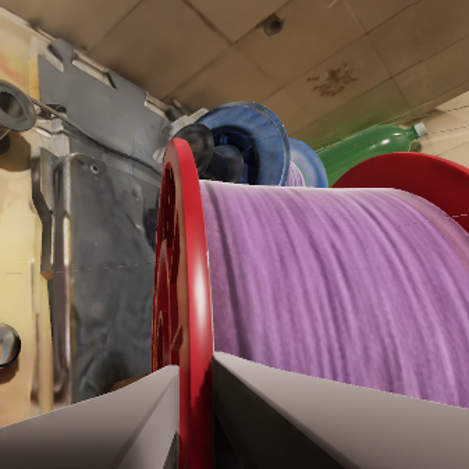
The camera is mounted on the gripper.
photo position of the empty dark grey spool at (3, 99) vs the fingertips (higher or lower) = Higher.
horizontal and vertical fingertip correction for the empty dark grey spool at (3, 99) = 0.17 metres to the left, then 0.11 metres up.
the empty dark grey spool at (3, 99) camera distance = 0.37 metres.
